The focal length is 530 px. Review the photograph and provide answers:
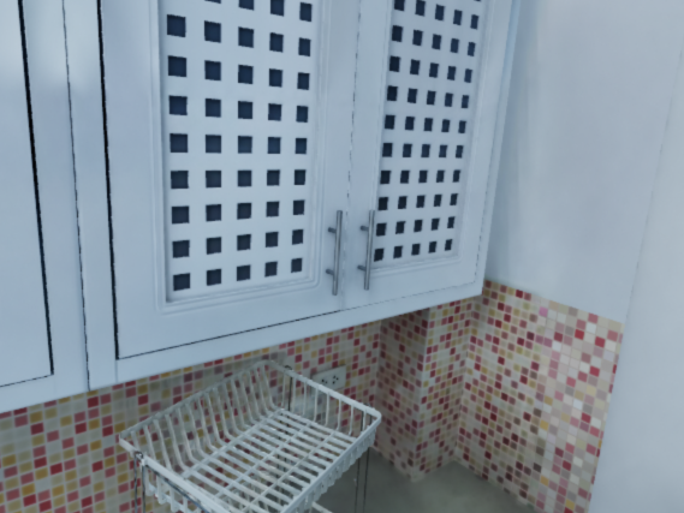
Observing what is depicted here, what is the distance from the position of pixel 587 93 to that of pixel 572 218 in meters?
0.28

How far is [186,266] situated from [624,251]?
3.008 ft

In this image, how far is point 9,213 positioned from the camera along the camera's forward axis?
2.059ft

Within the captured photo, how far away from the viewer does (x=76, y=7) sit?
2.042 ft

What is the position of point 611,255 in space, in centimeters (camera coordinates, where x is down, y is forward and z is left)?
(-0.3, 116.8, -59.9)

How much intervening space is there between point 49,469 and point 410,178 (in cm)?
91.4

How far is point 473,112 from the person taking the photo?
1106 millimetres

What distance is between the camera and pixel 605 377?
1210mm

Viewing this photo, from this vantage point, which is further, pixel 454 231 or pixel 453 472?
pixel 453 472

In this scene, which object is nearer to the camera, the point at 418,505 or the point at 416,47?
the point at 416,47

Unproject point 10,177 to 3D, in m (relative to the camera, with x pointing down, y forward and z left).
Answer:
(-0.092, 0.620, 0.384)

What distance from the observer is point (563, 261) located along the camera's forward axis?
4.137 ft

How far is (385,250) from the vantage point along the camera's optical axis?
1.05 meters

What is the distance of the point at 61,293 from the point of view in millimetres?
684

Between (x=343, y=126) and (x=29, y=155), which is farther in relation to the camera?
(x=343, y=126)

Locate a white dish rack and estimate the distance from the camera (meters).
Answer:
[357, 445], 0.983 meters

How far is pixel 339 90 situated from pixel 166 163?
31.3 cm

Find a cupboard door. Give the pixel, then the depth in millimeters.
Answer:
(408, 87), 980 millimeters

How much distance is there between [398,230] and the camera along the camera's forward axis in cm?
106.0
